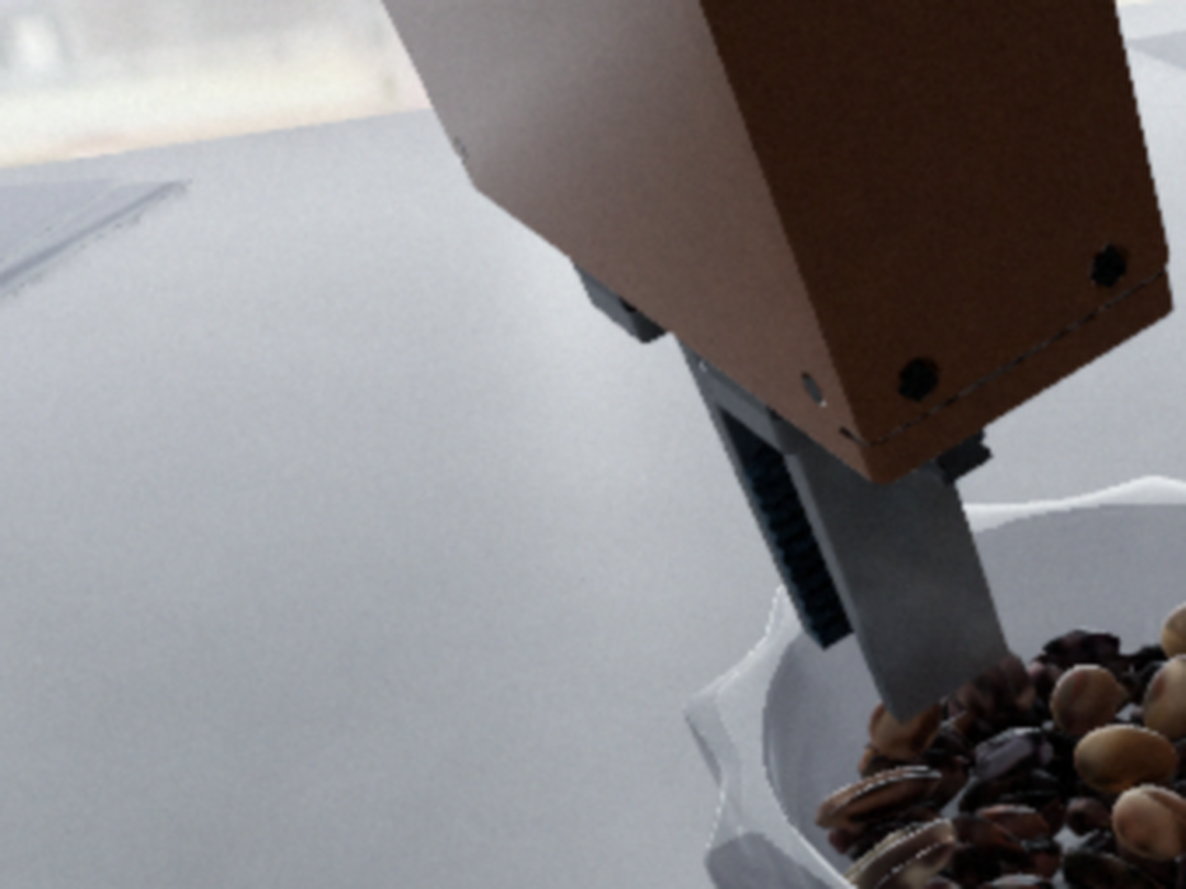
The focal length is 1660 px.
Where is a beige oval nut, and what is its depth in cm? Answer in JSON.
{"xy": [1114, 771], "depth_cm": 31.6}
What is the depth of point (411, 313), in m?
0.69
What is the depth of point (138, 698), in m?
0.44
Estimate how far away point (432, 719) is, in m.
0.42
